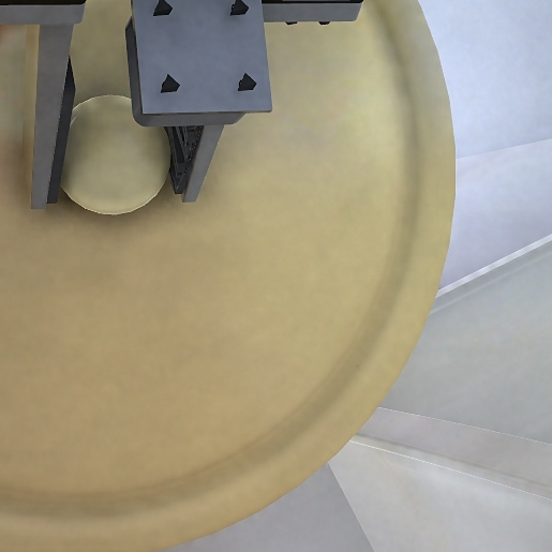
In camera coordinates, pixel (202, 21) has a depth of 30.9 cm.
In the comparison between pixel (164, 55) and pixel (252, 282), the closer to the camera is pixel (164, 55).
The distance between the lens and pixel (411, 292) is 46.4 cm.
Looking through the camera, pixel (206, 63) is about 30.8 cm away.
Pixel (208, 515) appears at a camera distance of 44.5 cm.
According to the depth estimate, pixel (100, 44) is 42.3 cm from the camera.
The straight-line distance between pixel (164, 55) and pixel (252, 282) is 14.2 cm.
